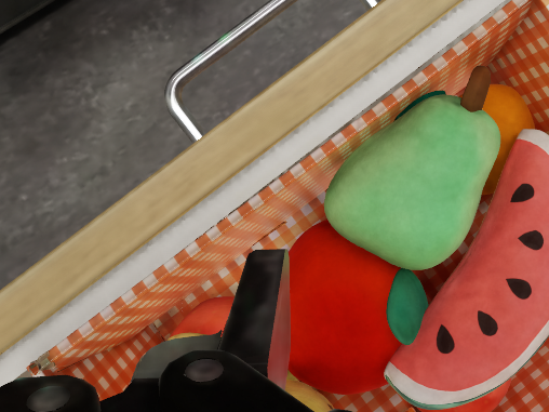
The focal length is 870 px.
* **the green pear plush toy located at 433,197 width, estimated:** 0.05 m
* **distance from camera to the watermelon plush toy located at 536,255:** 0.38 m
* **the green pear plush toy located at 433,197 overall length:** 0.08 m
